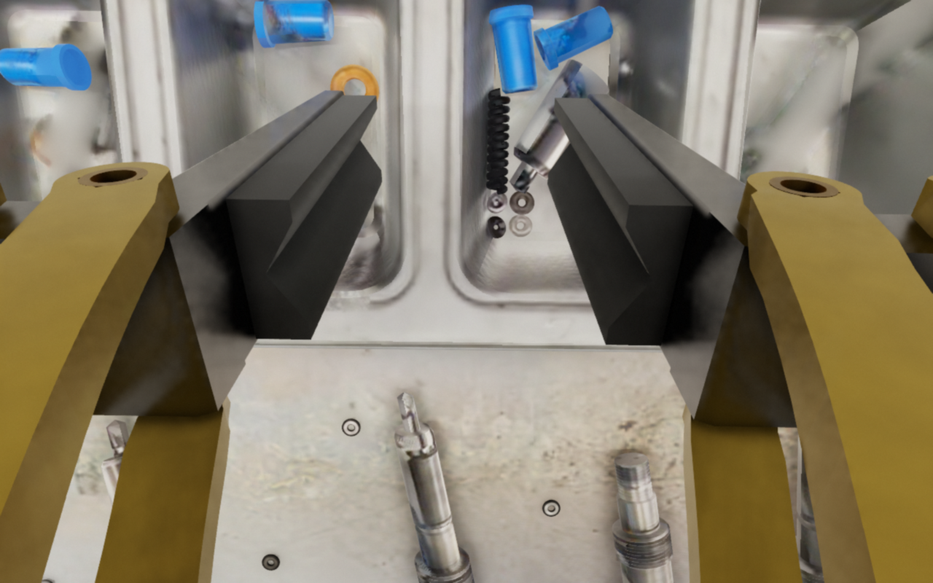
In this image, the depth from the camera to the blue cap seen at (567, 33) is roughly 16.9 centimeters.
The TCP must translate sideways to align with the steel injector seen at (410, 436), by 2.1 centimeters left.
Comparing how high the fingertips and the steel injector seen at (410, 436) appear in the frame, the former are higher.
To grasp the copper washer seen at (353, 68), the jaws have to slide left.
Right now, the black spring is 5.3 centimeters from the gripper tips.
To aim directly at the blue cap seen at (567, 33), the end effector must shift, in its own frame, up.
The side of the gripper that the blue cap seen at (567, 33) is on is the right.
